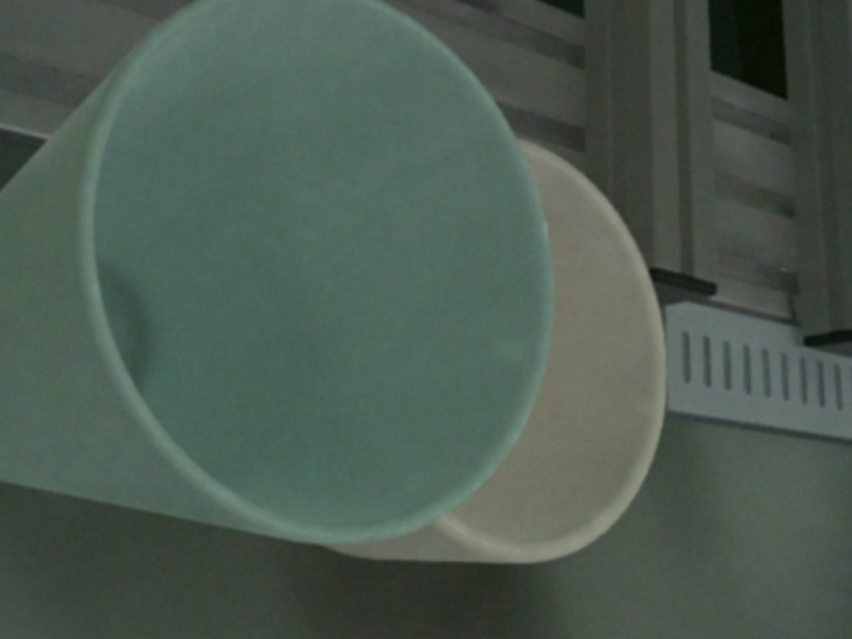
Is the pale green tumbler's width under 15 centimetres?
yes
Estimate the distance between the camera and the pale green tumbler. (in centimetres)
23.8 centimetres
